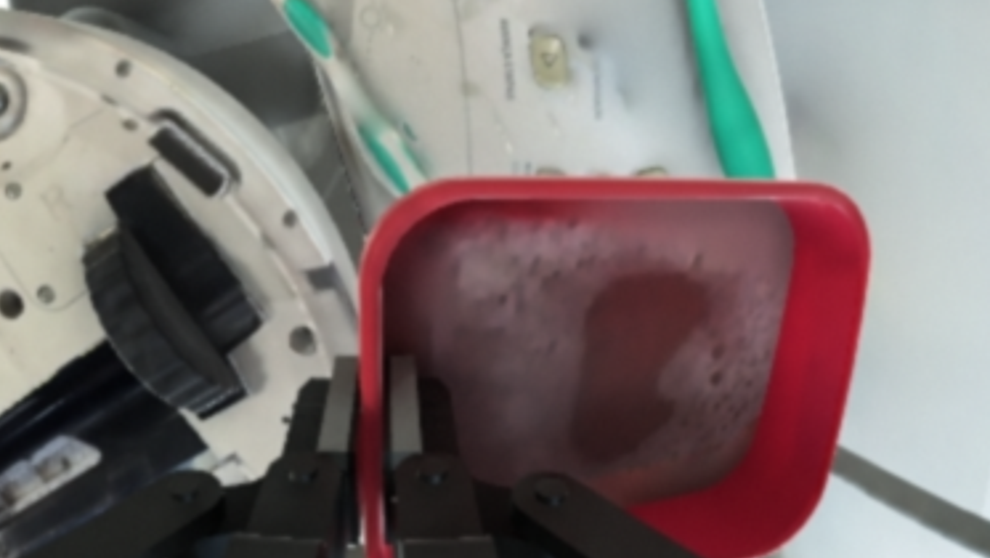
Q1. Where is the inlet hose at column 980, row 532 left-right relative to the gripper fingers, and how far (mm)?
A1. 274 millimeters to the right

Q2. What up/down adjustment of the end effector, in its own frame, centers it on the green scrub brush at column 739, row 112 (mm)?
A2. 45 millimeters up

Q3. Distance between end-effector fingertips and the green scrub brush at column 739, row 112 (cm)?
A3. 20.5 centimeters

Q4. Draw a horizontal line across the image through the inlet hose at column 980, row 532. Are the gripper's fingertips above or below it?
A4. above

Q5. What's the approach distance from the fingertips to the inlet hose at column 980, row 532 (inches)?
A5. 1.7 inches

